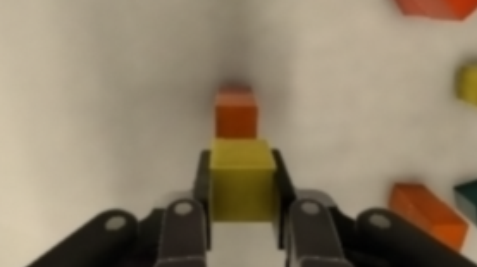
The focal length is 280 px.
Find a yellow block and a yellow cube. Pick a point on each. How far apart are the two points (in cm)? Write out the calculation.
Yellow block: pixel (467, 81), depth ≈ 20.6 cm
Yellow cube: pixel (250, 164), depth ≈ 10.9 cm
Gap across the image ≈ 17.1 cm
Depth gap = 20.6 - 10.9 = 9.7 cm
Straight-line distance = sqrt(gap across the image^2 + depth gap^2) = sqrt(17.1^2 + 9.7^2) = 19.7 cm
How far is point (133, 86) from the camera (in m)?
0.218
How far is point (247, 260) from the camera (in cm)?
27.3
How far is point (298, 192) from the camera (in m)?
0.100
